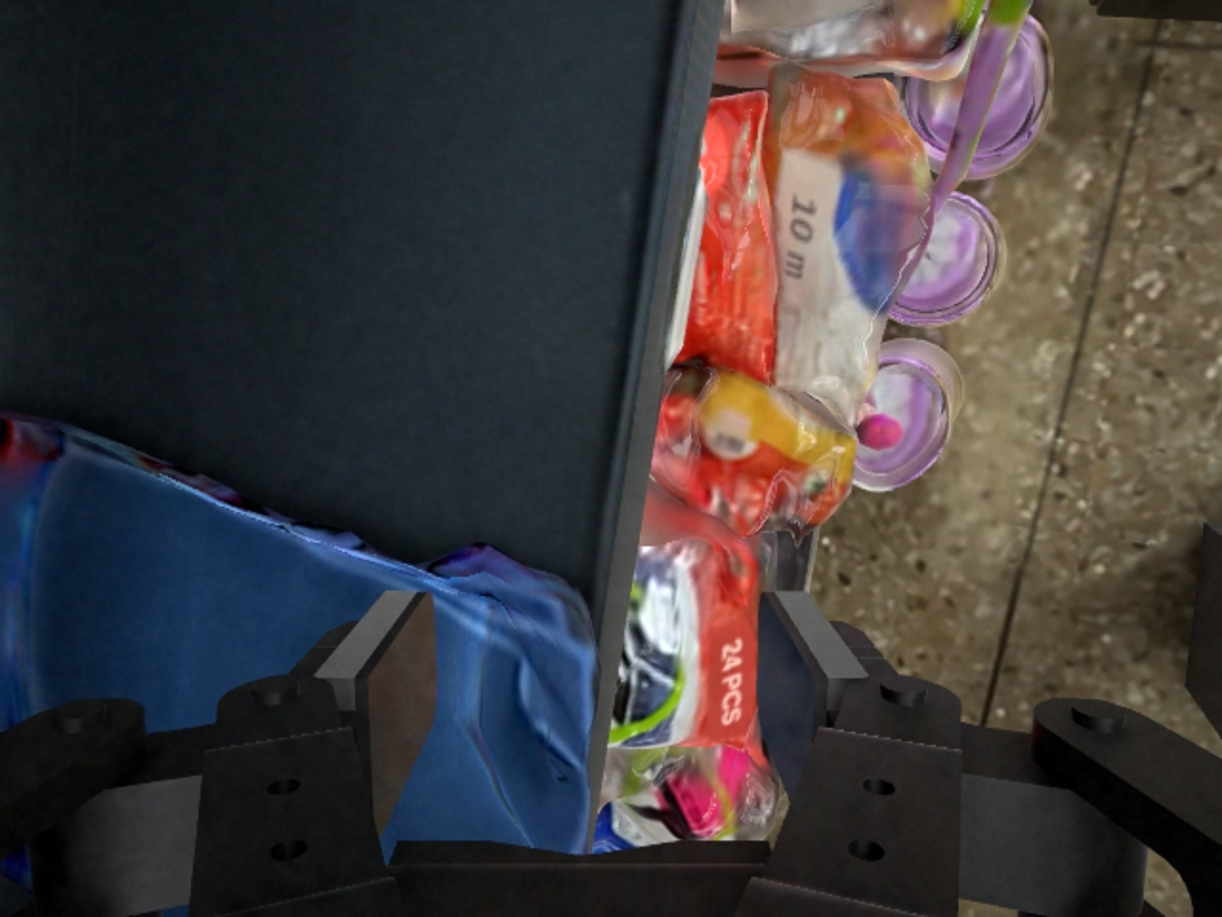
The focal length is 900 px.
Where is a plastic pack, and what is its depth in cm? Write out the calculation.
Pixel: (871, 201)
Opposite edges: (773, 249), (929, 242)
Size in the image = √((929 - 773)² + (249 - 242)²) = 156 px
Actual size ≈ 9.8 cm
Distance from the camera = focal length × actual size / size in the image = 900 × 9.8 / 156 = 56.5 cm
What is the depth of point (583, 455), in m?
0.329
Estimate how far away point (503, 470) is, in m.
0.341
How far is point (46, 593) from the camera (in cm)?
40.7
